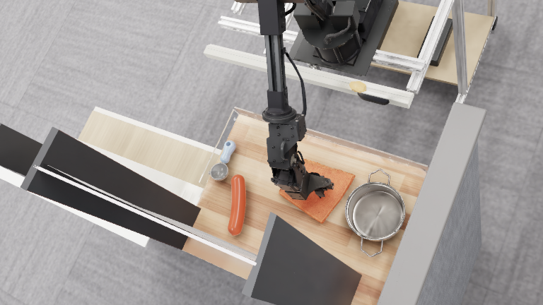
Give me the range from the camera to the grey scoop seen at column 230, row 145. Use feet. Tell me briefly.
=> Estimated at 3.5 ft.
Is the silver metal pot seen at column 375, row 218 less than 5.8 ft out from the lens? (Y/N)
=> Y
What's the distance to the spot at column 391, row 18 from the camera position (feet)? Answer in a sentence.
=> The depth is 5.4 ft.
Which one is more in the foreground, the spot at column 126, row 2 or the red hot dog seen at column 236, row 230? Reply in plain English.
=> Going with the red hot dog seen at column 236, row 230.
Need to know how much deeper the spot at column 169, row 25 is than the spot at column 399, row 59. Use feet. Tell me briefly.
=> 3.4 ft, approximately.
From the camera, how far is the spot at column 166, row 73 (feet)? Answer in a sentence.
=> It's about 6.5 ft away.
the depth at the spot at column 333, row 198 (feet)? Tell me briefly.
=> Maybe 3.2 ft.
